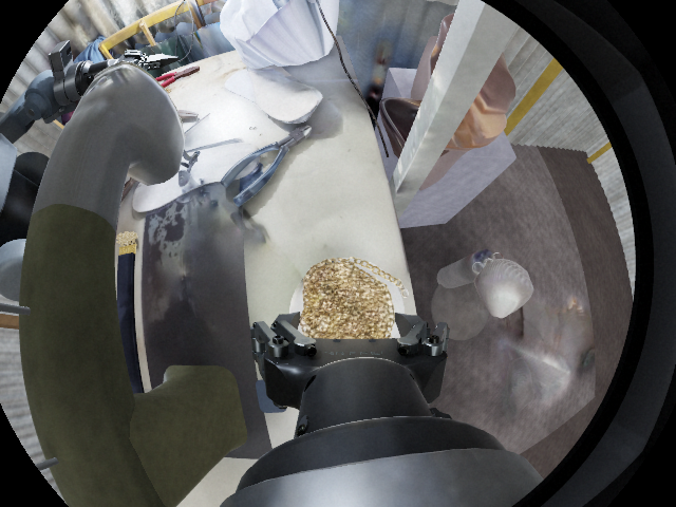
Q: Distance of the red handled pliers at (174, 75) from the lens?
A: About 406 millimetres.
Q: What's the range from the camera to the insole at (293, 106)?
A: Around 361 millimetres.
Q: Distance from camera to point (316, 336): does it exceed 340 millimetres? (yes/no)
A: no
Q: Depth to point (149, 263), please.
A: I'd say 310 millimetres.
Q: Which is further off, point (62, 168) or point (266, 111)?
A: Farther: point (266, 111)
Q: whats closer to the camera point (287, 89) or point (116, 365)
A: Closer: point (116, 365)
